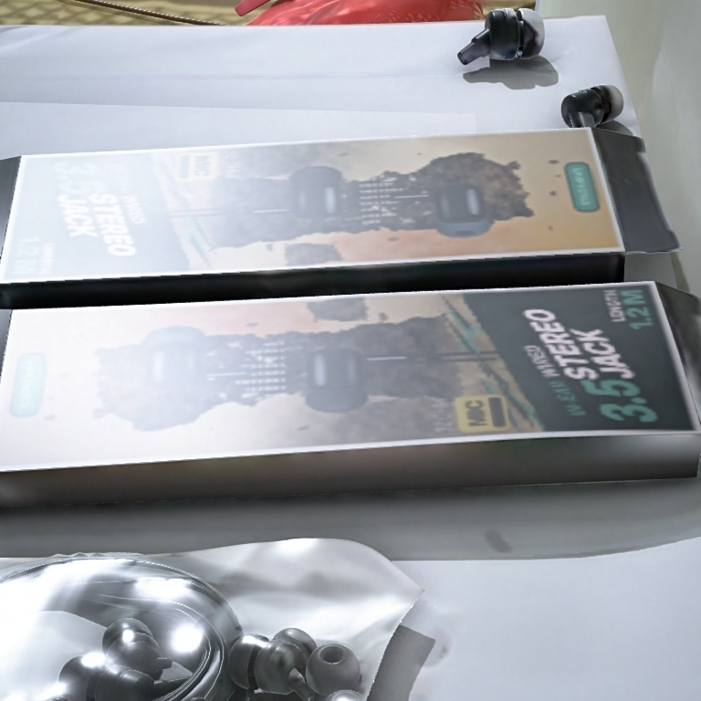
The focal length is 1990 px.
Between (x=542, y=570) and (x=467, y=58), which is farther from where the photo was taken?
(x=467, y=58)

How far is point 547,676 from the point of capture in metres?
0.46

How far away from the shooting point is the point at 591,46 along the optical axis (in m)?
0.71

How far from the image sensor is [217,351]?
1.754 ft

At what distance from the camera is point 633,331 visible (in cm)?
53.6

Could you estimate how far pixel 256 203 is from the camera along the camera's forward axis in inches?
23.42

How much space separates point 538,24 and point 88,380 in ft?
0.82

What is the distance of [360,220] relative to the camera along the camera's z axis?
1.919 feet

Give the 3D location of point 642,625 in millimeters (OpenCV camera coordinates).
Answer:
(69, 65, 472)

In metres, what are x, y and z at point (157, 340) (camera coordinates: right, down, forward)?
(-0.052, -0.003, 0.540)

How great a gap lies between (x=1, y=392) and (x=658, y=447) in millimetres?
171

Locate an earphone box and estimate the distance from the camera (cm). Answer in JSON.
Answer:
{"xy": [272, 434], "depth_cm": 50.5}

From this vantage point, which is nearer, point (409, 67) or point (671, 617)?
point (671, 617)

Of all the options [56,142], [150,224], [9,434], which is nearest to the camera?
[9,434]

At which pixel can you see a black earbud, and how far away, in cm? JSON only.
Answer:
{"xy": [523, 27], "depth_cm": 70.1}

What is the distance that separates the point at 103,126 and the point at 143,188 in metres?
0.07

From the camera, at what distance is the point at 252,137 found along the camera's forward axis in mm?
664

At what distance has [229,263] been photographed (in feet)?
1.87

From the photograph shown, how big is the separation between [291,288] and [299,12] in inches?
57.93
